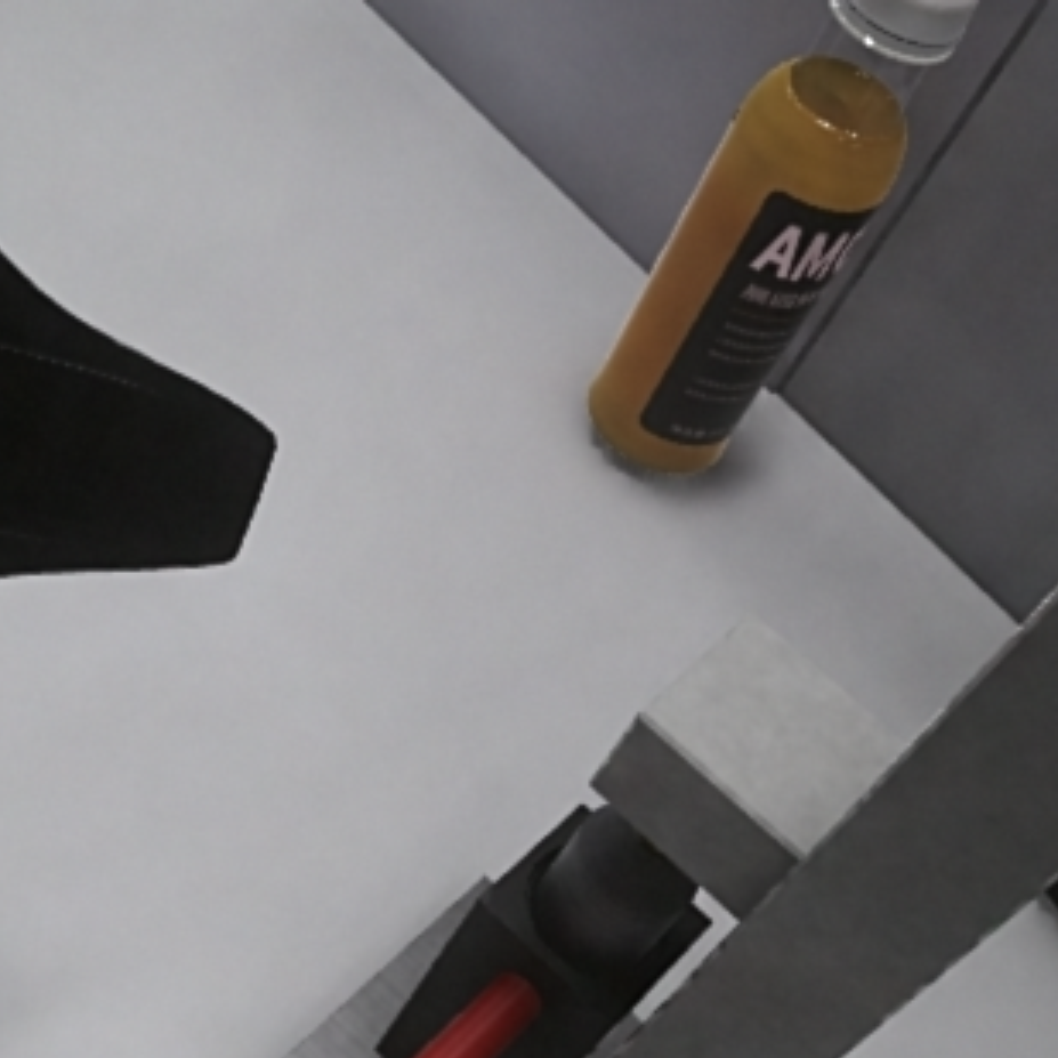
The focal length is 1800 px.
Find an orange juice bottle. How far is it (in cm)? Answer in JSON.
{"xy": [707, 357], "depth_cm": 59.7}
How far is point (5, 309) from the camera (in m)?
0.214
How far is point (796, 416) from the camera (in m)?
0.686
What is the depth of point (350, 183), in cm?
69.3
